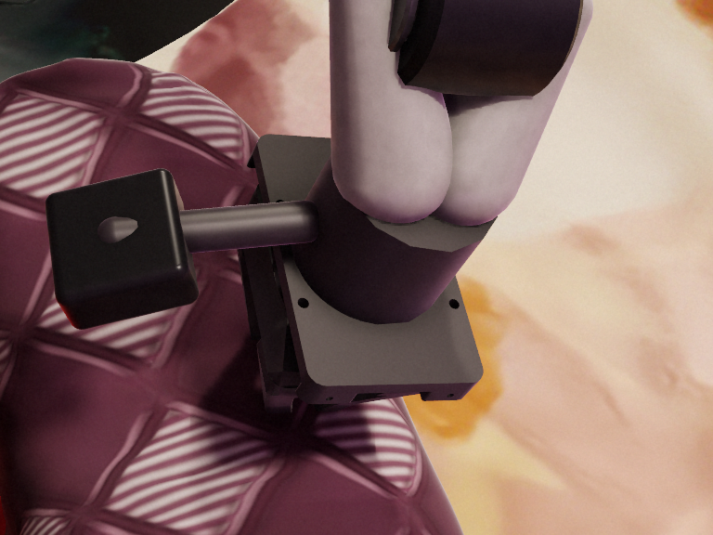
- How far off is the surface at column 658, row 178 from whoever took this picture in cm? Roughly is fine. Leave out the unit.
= 68
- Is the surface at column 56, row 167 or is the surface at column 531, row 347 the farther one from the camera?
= surface at column 531, row 347
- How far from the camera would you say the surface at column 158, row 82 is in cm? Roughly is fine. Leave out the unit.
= 59
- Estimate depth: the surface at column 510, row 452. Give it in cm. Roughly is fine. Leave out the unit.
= 62
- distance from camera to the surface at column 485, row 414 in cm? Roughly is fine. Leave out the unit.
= 64
